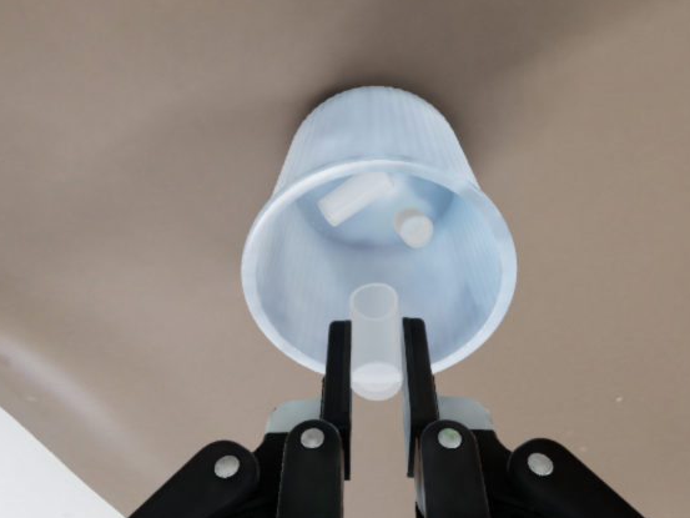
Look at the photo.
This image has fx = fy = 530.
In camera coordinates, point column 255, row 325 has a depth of 12.3 in.
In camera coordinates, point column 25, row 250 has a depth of 11.4 in.
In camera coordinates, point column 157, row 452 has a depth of 14.8 in.
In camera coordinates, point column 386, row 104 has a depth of 8.2 in.
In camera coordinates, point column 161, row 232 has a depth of 11.0 in.
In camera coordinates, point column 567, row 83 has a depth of 9.1 in.
